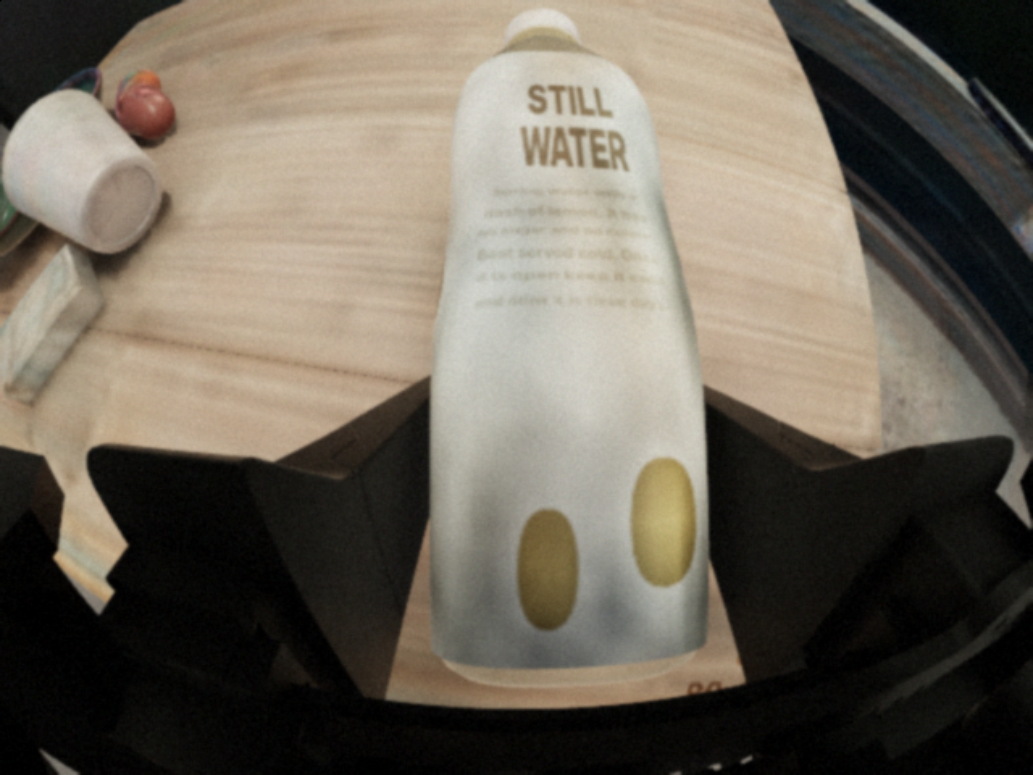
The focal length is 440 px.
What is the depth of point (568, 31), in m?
0.128
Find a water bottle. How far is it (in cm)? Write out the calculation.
Pixel: (565, 347)
Edge pixels: (432, 356), (700, 356)
Size in pixels = 700 − 432 = 268 px
Real size ≈ 5.0 cm
Depth = focal length × real size / size in pixels = 440 × 5.0 / 268 = 8.2 cm
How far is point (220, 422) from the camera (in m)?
0.165
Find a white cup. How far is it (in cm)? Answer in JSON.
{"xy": [75, 175], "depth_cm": 13.1}
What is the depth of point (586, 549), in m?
0.067
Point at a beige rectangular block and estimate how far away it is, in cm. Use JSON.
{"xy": [63, 283], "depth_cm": 16.0}
